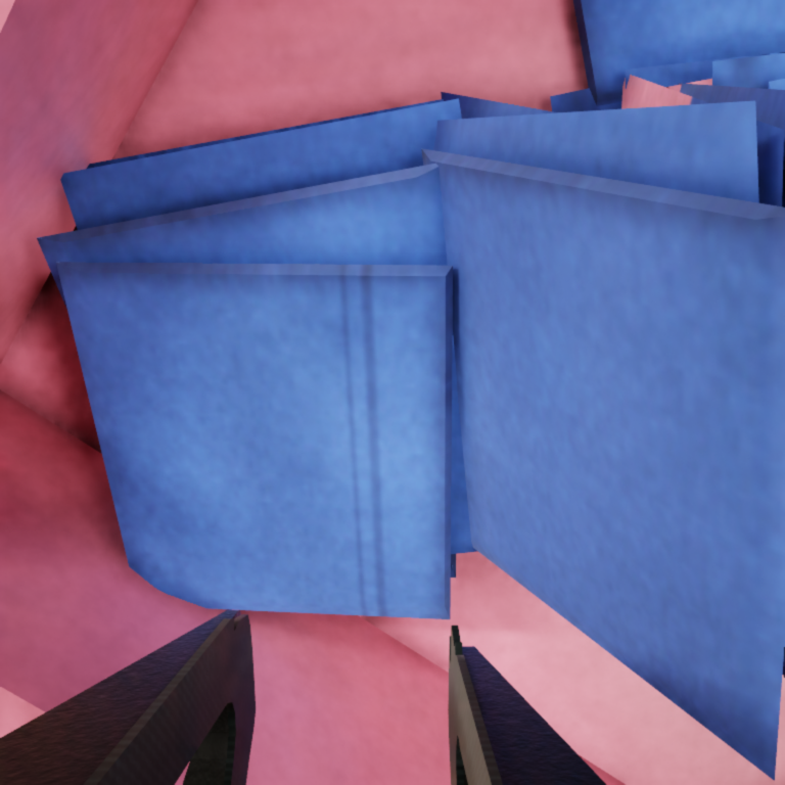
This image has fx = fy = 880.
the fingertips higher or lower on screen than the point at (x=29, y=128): lower
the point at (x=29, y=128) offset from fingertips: left by 5.3 centimetres, up by 5.7 centimetres, forward by 5.6 centimetres
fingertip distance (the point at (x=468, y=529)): 8.0 centimetres
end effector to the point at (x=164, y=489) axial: 7.2 centimetres
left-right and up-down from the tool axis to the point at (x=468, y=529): right by 2.1 centimetres, down by 2.6 centimetres
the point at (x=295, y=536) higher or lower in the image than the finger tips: higher
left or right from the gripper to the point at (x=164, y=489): left
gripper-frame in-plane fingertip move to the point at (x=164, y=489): left by 4.2 centimetres, down by 1.6 centimetres
